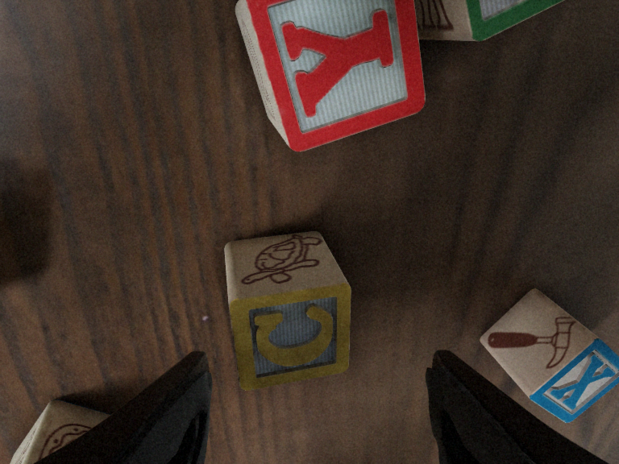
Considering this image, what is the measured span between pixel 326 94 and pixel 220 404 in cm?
11.9

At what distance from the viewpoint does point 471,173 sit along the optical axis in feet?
0.421

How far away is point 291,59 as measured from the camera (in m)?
0.073

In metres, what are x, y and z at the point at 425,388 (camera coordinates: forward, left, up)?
(0.169, -0.049, -0.066)

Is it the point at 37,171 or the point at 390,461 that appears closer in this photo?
the point at 37,171

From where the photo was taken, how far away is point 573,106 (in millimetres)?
126

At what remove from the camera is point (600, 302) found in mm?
170

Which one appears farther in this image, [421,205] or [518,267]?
[518,267]

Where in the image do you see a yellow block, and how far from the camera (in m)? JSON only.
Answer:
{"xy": [301, 285], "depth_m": 0.097}

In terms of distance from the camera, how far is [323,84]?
7.6 cm

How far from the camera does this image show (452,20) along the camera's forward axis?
0.269ft

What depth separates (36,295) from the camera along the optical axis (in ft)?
0.373

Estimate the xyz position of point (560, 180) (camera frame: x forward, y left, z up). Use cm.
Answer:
(13.7, -8.6, 1.7)

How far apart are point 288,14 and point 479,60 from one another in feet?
0.219

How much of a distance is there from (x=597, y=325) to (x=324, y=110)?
0.170 meters

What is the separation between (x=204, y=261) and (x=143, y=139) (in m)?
0.039

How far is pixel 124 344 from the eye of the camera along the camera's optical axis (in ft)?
0.417

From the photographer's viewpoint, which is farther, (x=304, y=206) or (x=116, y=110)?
(x=304, y=206)
